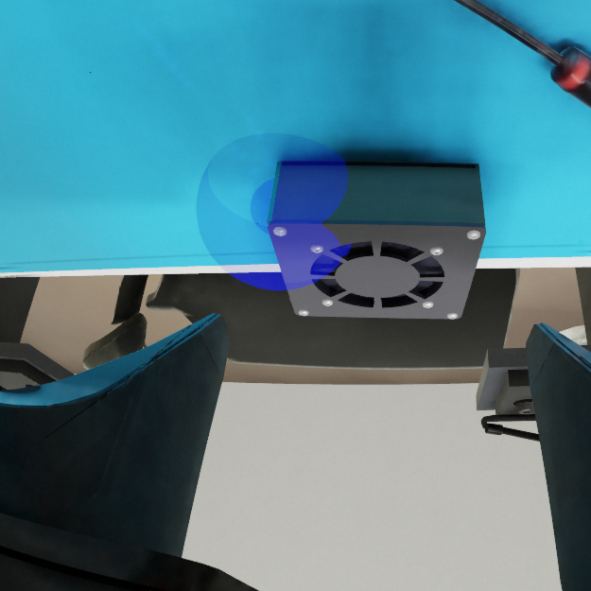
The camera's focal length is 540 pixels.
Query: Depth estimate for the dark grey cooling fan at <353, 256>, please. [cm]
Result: 17 cm
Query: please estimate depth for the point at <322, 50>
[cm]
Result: 13 cm
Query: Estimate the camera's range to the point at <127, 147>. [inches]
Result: 7 in
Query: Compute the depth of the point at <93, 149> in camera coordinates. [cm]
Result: 17 cm
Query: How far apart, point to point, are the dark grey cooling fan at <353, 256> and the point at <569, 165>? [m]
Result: 0.07 m
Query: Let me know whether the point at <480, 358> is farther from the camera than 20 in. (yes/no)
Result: yes
